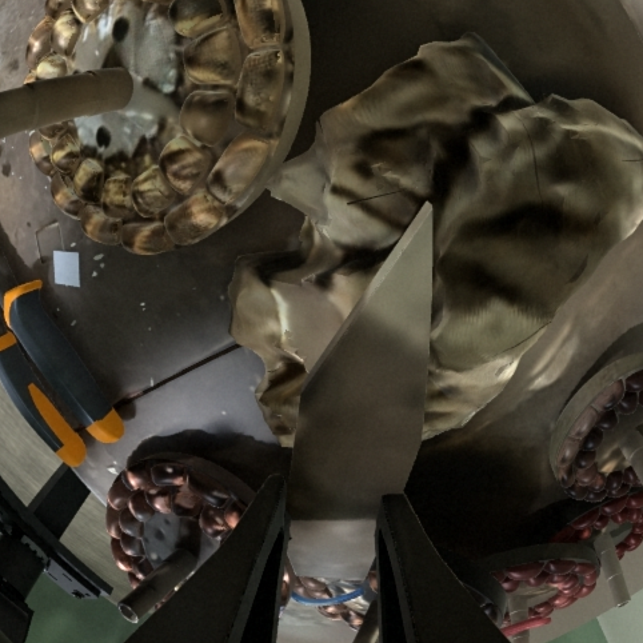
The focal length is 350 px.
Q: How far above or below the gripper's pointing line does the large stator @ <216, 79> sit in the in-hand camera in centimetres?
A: 11.1cm up.
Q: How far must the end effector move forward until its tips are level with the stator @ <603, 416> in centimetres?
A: 6.2cm.
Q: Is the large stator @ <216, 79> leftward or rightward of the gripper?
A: Left.
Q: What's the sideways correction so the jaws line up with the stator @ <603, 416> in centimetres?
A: 16.0cm to the right.
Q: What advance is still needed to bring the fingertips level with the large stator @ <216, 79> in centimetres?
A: 5.1cm.
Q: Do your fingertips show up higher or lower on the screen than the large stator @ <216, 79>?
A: Lower.
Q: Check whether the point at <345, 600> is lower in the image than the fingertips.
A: Yes.
